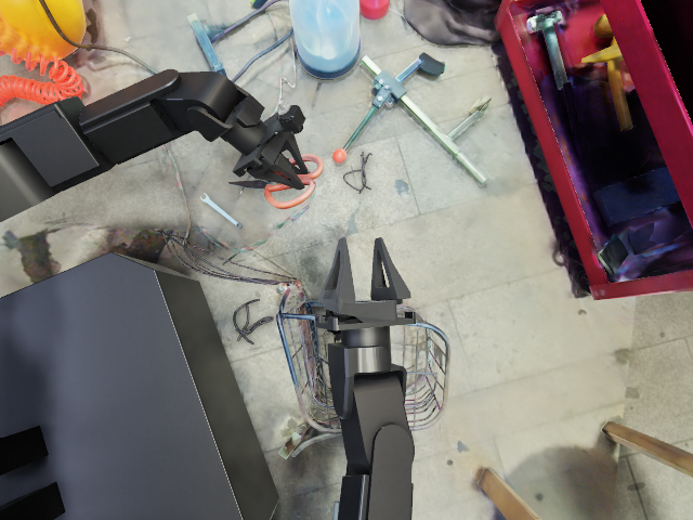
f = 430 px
The wooden stool at <681, 462> lies at roughly 68.4cm from the camera.
Measured from the camera, the closer of the red handled scissors at <299, 199> and the dark blue box at <649, 196> is the red handled scissors.
Measured in 3D, the distance from the dark blue box at <649, 196> to the red handled scissors at <299, 199> is 69.2cm.
From the viewpoint of this photo, the wire basket at <311, 350> is 85.3cm away.
The picture puts pixel <494, 303> at a depth of 95.2cm.
